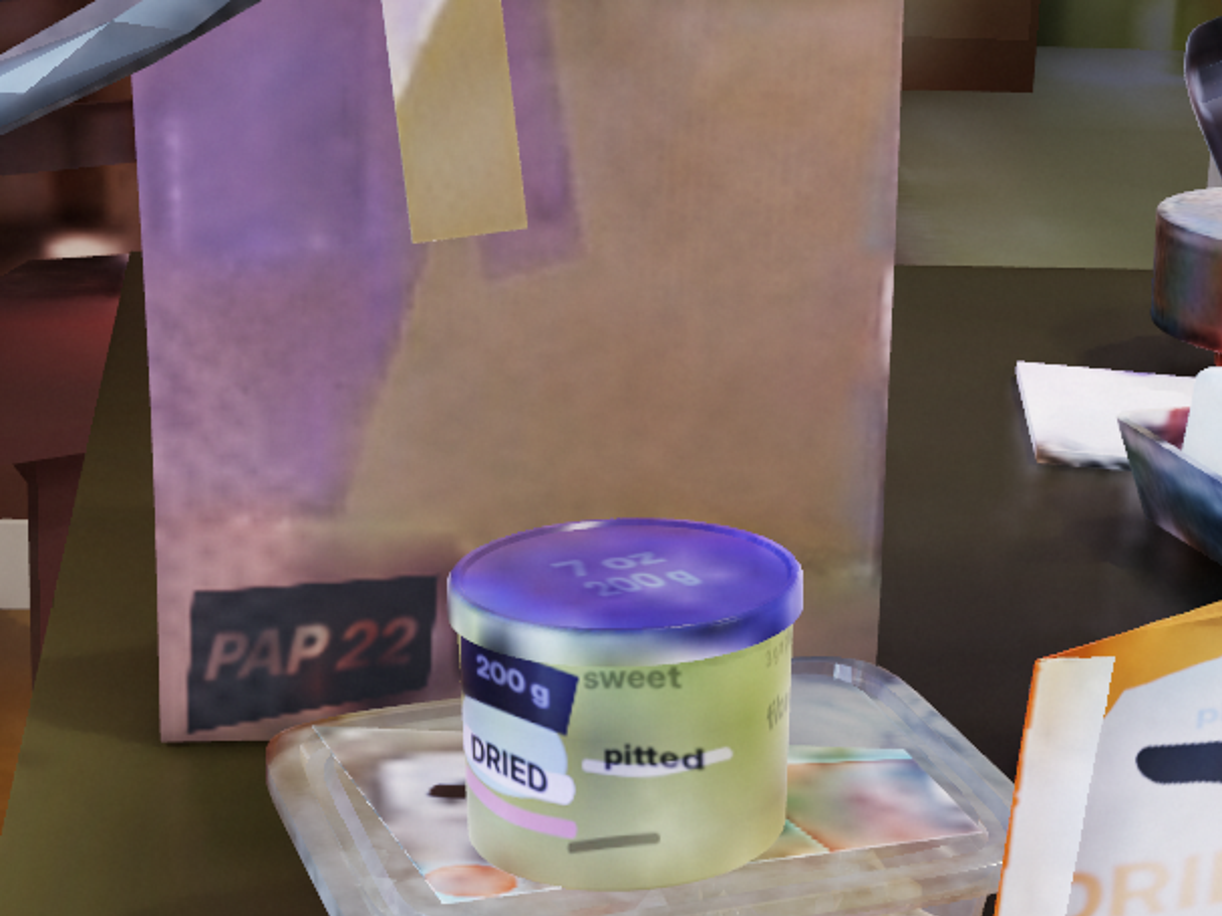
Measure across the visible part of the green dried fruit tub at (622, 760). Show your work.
True span ≈ 7.7 cm
Edge pixels: (465, 765), (786, 755)
Apparent span = √((786 − 465)² + (765 − 755)²) = 321 px
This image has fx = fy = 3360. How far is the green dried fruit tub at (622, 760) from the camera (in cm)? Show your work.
Distance = focal length × true span / apparent span = 3360 × 7.7 / 321 = 80.6 cm
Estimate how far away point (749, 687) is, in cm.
78.0
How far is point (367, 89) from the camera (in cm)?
95.4
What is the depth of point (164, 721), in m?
1.022
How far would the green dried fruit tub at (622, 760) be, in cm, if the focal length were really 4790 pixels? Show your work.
Distance = focal length × true span / apparent span = 4790 × 7.7 / 321 = 114.9 cm
